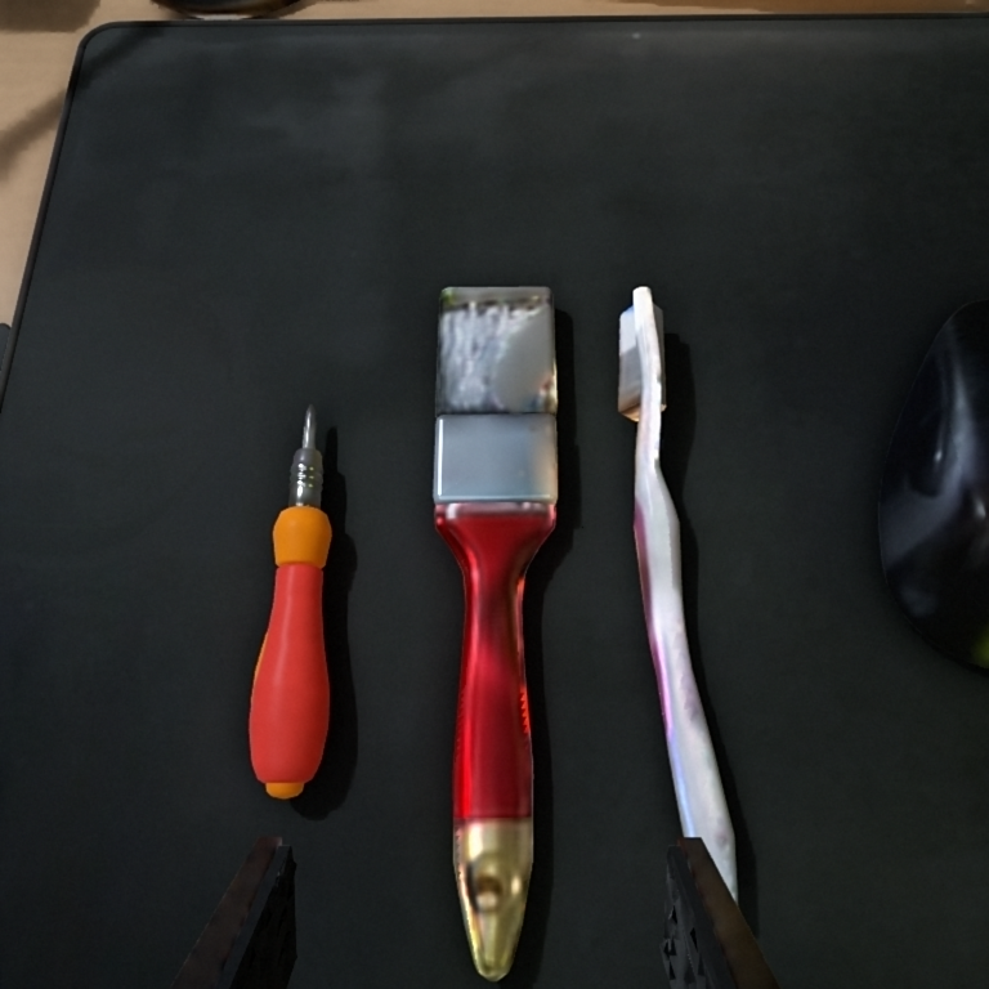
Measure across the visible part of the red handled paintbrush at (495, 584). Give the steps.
Real span ≈ 19.5 cm
Edge pixels: (495, 287), (495, 980)
Apparent span = 980 - 287 = 693 px
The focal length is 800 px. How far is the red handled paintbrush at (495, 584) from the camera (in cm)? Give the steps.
Distance = focal length × real span / apparent span = 800 × 19.5 / 693 = 22.5 cm
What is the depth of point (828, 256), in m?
0.274
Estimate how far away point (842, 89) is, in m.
0.297
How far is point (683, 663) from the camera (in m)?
0.220
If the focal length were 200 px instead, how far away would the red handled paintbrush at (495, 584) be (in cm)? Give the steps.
Distance = focal length × real span / apparent span = 200 × 19.5 / 693 = 5.6 cm
